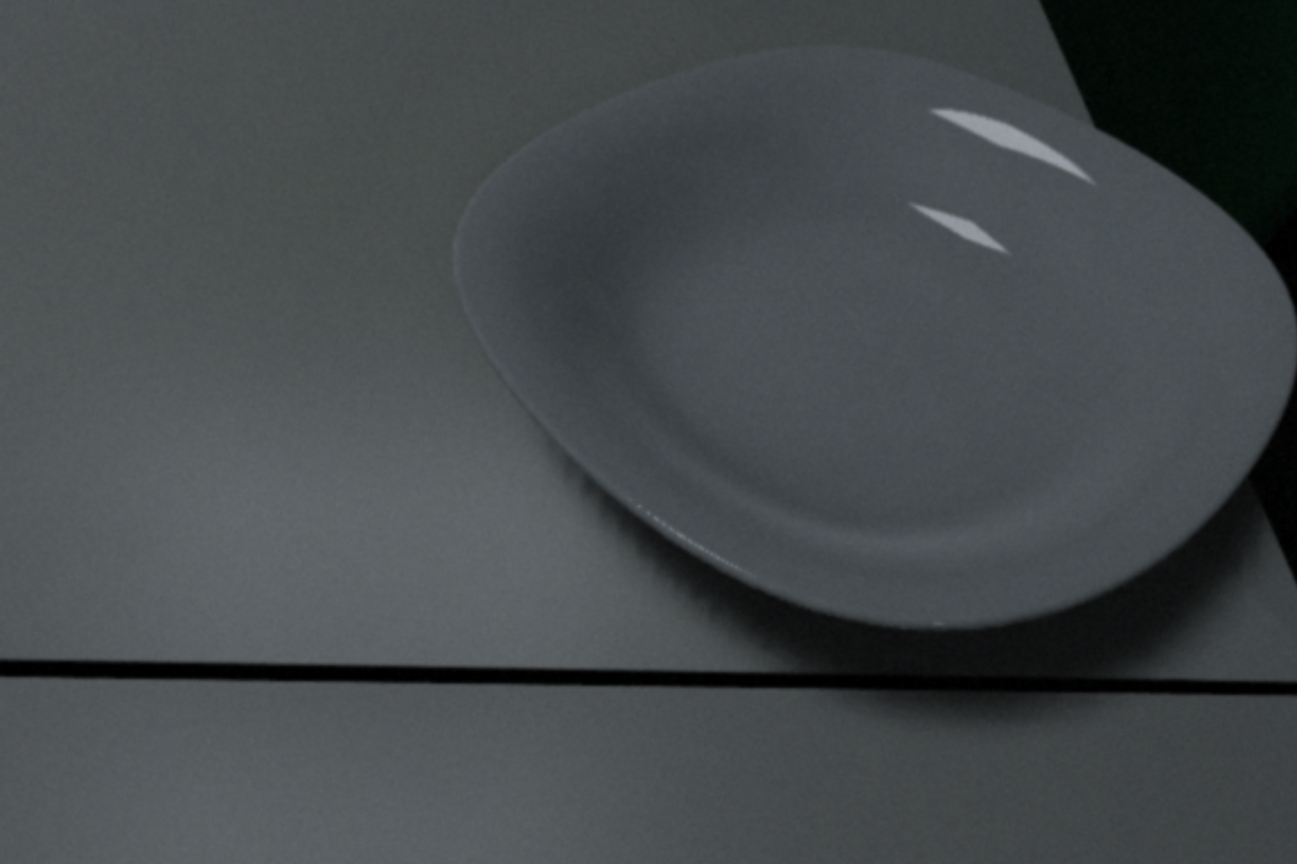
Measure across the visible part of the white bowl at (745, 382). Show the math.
Actual span ≈ 21.1 cm
Edge pixels: (515, 153), (1222, 506)
Span in pixels = √((1222 - 515)² + (506 - 153)²) = 790 px
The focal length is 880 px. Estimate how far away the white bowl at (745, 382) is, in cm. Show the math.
Depth = focal length × actual span / span in pixels = 880 × 21.1 / 790 = 23.5 cm
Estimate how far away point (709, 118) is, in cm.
29.2
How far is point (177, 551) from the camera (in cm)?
22.0
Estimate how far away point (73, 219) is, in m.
0.293
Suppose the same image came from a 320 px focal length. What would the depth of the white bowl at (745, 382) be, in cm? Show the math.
Depth = focal length × actual span / span in pixels = 320 × 21.1 / 790 = 8.5 cm
